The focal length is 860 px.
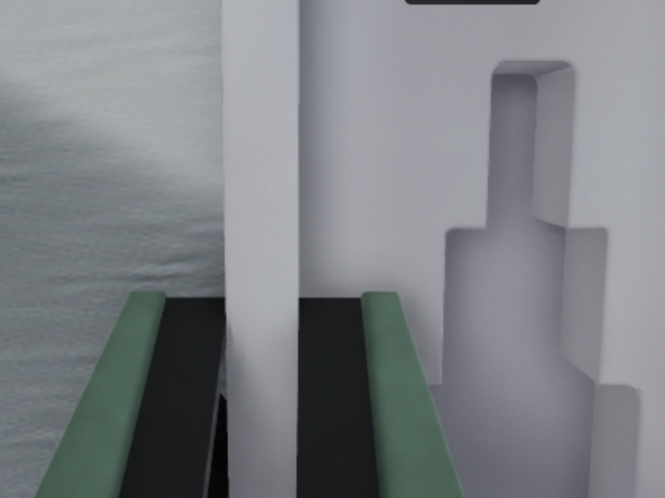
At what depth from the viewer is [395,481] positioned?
0.250ft

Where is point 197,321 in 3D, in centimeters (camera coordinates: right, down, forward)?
(-1.6, 0.8, 9.8)

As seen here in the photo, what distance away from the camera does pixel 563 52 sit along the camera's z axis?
0.375 feet

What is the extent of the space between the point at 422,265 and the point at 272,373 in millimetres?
29

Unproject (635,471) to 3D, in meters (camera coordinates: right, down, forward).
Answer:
(0.043, 0.032, 0.122)

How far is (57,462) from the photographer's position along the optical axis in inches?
3.05

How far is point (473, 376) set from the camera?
0.457ft

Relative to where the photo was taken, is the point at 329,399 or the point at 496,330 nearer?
the point at 329,399

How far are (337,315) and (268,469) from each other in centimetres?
2.1

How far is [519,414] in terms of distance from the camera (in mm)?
140

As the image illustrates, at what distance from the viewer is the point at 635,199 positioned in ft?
0.38

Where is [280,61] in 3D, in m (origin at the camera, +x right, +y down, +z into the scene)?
(-0.006, -0.021, 0.096)

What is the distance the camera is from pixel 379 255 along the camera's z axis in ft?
0.38

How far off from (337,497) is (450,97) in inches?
2.34

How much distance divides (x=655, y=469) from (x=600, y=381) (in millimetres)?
15

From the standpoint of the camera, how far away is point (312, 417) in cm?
8.5

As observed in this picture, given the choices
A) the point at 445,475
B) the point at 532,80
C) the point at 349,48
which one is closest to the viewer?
the point at 445,475

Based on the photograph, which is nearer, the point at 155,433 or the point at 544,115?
the point at 155,433

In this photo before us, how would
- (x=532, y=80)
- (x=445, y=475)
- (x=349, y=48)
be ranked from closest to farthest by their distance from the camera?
(x=445, y=475) < (x=349, y=48) < (x=532, y=80)

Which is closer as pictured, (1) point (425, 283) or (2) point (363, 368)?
(2) point (363, 368)

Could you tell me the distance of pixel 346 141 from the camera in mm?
115

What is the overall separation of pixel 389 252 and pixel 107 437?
0.163 feet
